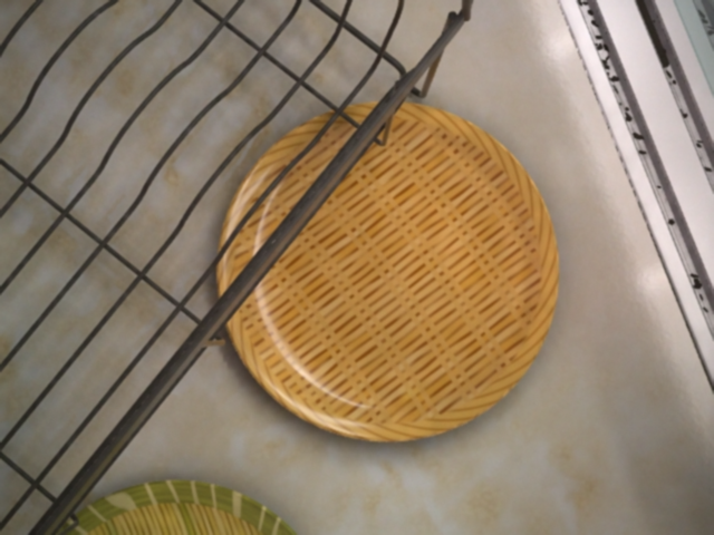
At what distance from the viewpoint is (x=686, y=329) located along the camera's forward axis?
20.70 inches

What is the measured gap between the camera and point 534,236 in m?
0.517

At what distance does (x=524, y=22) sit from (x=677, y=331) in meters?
0.188

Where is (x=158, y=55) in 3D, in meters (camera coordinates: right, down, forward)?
(-0.110, -0.118, 0.546)

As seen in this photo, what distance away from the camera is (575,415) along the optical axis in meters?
0.522

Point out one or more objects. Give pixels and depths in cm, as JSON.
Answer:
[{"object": "black wire dish rack", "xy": [162, 381], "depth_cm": 37.2}]

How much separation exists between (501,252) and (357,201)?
0.268 feet

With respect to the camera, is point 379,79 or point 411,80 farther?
point 379,79

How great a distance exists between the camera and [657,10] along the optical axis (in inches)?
21.41

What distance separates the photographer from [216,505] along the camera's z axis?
50.8 cm

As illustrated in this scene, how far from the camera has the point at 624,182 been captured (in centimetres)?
53.4

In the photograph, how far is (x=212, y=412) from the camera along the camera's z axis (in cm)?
52.6

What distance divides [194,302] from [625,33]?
279mm

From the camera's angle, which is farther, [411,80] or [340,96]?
[340,96]

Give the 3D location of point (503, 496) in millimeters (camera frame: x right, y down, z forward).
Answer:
(77, 121, 519)

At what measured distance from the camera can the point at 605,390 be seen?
0.523 meters

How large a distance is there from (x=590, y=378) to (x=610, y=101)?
151 mm

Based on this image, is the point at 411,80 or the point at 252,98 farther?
the point at 252,98
